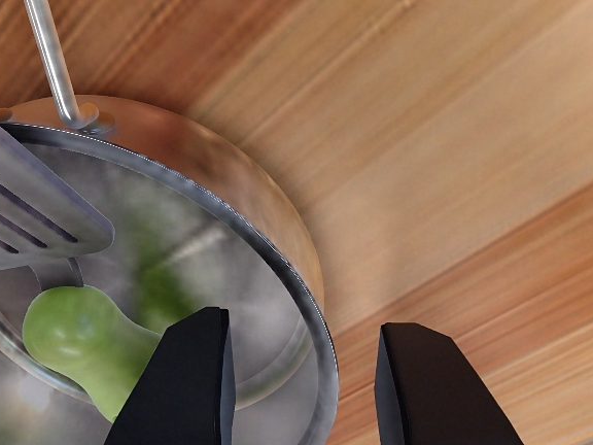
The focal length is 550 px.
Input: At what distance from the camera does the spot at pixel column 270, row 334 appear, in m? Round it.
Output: The camera is 0.13 m from the spot at pixel column 270, row 334.
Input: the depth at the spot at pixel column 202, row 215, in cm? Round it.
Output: The depth is 12 cm.
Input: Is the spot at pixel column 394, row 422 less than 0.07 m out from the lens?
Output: no
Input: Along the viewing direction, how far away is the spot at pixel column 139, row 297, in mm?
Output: Around 131 mm.
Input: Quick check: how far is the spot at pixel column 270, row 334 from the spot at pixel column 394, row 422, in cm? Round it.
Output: 5 cm
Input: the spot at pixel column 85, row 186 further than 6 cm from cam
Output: yes
